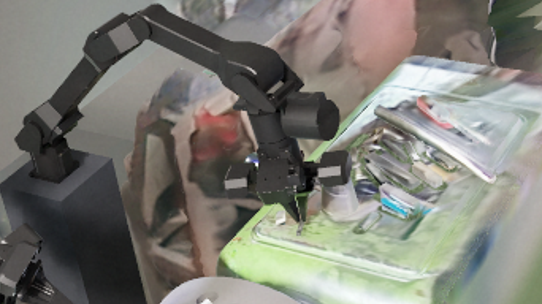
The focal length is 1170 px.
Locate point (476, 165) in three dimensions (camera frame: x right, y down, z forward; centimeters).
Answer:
(31.8, 2.1, 180.6)

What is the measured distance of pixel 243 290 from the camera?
1.589 m

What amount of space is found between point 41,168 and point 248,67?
545 mm

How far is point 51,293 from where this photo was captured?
1.434 metres

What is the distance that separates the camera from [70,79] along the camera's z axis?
6.013 feet

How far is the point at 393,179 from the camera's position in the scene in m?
1.830

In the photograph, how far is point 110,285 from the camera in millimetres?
2090

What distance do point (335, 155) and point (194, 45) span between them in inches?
10.11

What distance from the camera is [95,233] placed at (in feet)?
6.652

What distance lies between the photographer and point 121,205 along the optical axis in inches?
81.73

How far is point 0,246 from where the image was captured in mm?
1468

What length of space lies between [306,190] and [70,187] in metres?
0.477

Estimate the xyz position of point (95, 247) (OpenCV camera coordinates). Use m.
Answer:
(-0.304, 0.167, 2.035)

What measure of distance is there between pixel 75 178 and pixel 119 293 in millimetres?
256

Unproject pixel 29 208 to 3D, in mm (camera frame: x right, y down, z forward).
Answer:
(-410, 95, 1989)

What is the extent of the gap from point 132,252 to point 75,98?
0.390 m

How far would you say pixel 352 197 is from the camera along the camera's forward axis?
1.761m
